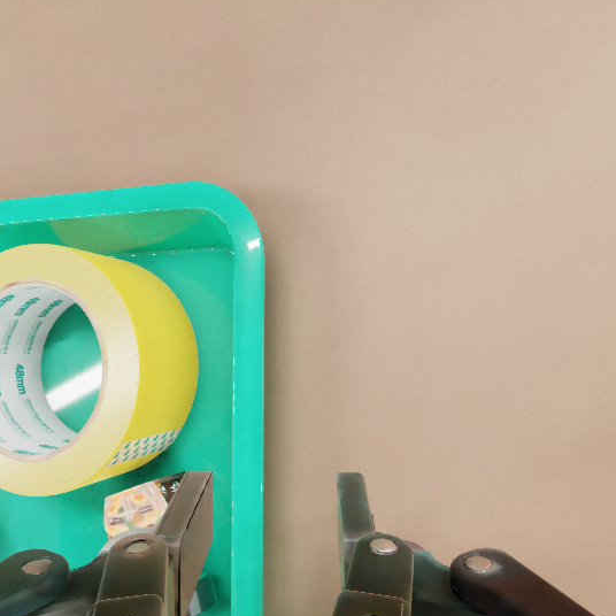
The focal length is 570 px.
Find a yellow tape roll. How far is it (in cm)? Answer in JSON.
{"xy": [23, 310], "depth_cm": 28.2}
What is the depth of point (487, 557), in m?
0.112
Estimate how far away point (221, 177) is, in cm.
28.3
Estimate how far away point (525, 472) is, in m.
0.237
